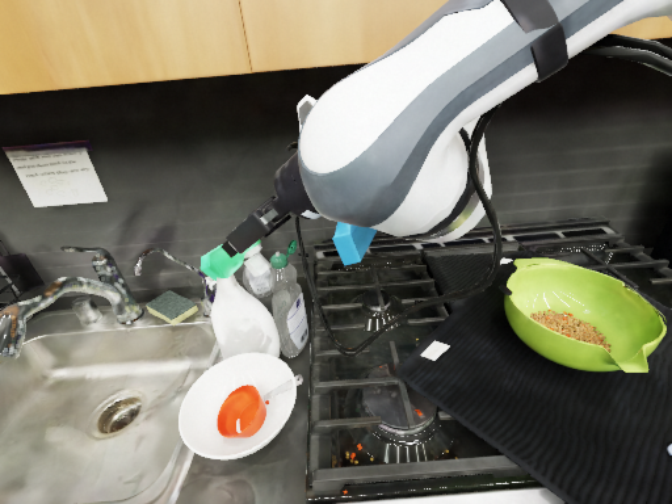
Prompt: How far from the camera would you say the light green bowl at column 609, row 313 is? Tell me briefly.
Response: 50.0 cm, roughly.

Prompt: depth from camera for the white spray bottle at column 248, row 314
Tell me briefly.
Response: 55.1 cm, roughly.

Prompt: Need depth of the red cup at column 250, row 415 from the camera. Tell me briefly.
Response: 52.7 cm.

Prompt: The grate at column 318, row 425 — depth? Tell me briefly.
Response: I'd estimate 41.5 cm.

